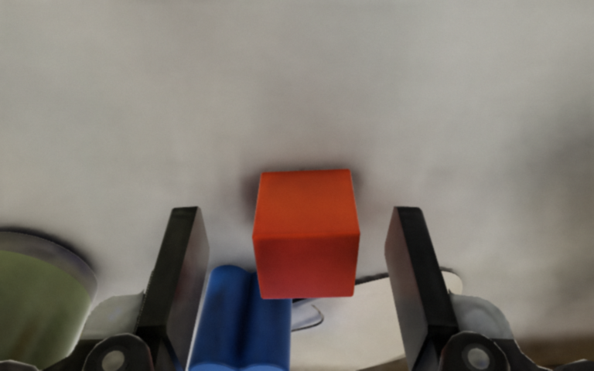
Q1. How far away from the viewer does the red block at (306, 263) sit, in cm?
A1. Depth: 11.6 centimetres.

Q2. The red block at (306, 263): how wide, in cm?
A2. About 2.9 centimetres across.

